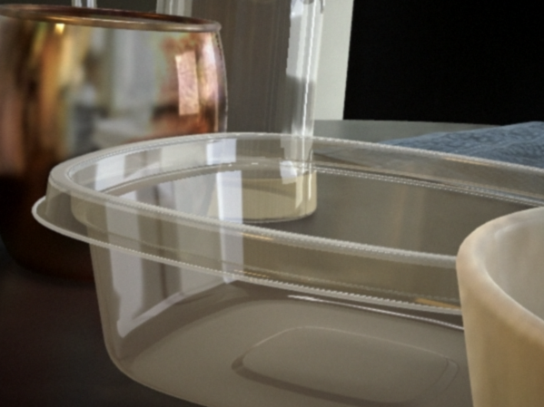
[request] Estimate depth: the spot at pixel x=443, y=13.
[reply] 226.8 centimeters
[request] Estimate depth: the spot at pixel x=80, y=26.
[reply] 39.8 centimeters
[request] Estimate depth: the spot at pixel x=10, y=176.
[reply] 41.3 centimeters
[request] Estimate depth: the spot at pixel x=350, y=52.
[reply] 231.7 centimeters
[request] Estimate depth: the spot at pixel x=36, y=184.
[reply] 40.8 centimeters
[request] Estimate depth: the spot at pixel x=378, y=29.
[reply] 228.7 centimeters
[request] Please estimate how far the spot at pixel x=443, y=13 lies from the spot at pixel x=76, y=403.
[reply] 204.0 centimeters
